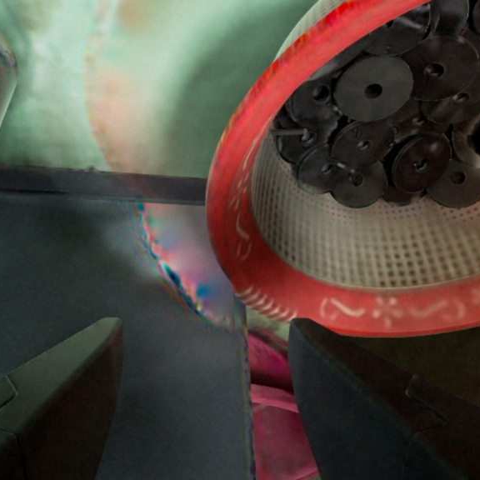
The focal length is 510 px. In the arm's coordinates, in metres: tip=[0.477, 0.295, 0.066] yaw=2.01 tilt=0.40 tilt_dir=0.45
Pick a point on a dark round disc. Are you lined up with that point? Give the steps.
Dark round disc: pixel (410, 173)
Spot straight below the gripper: (199, 9)
Error right in the picture ~ 0.103 m
Error up in the picture ~ -0.068 m
Picture right, in the arm's axes = (cos(yaw), sin(yaw)) = (cos(2.01), sin(2.01)) = (-0.425, 0.905)
Picture up, in the arm's axes = (-sin(yaw), cos(yaw)) = (-0.905, -0.425)
Move = error right * picture right + error up * picture up = 0.103 * (-0.425, 0.905) + (-0.068) * (-0.905, -0.425) = (0.018, 0.122) m
New position = tip + move = (0.477, 0.295) + (0.018, 0.122) = (0.495, 0.417) m
Distance to move = sqrt(0.018**2 + 0.122**2) = 0.123 m
Lined up (within 0.02 m)? 0.123 >= 0.02, so no
